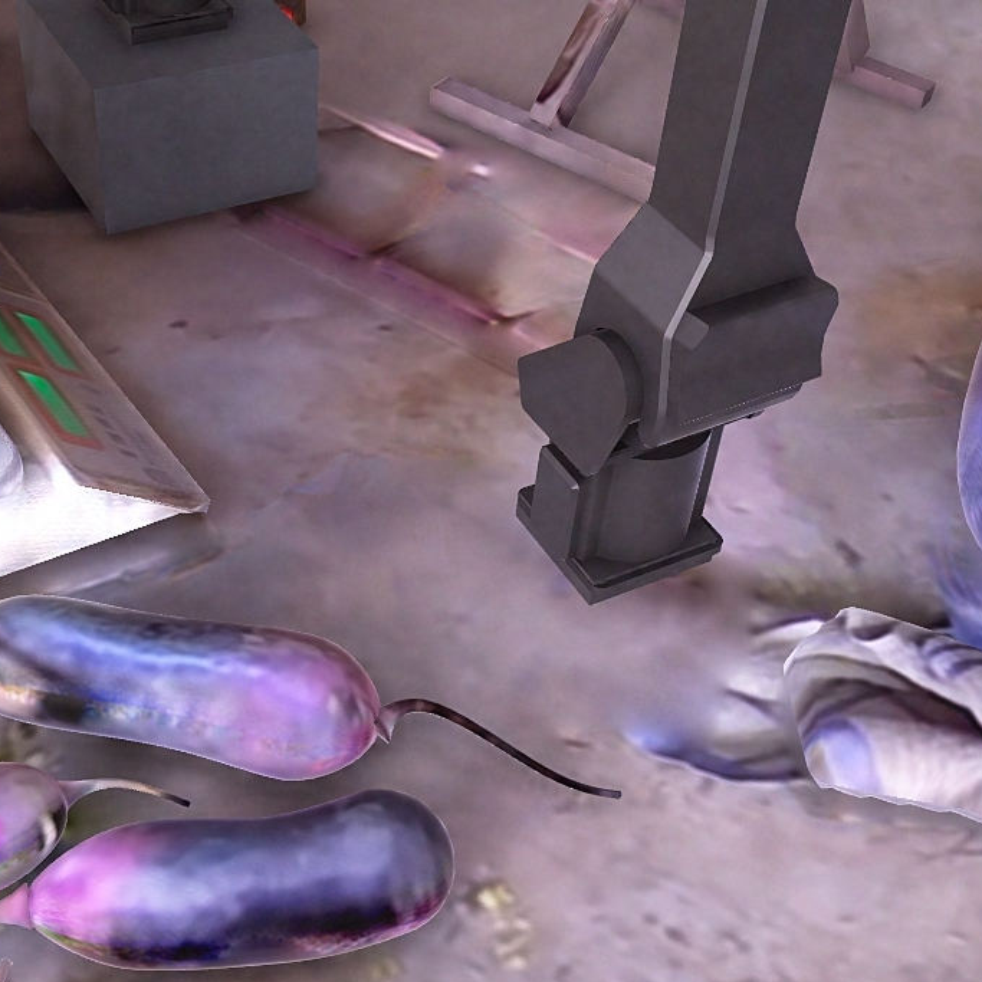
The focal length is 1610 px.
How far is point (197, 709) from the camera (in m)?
0.66
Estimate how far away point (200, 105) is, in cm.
94.5
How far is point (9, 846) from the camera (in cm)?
61.4
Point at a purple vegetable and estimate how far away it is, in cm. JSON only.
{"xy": [269, 696], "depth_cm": 66.0}
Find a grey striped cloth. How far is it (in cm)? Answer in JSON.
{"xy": [971, 712], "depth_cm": 69.7}
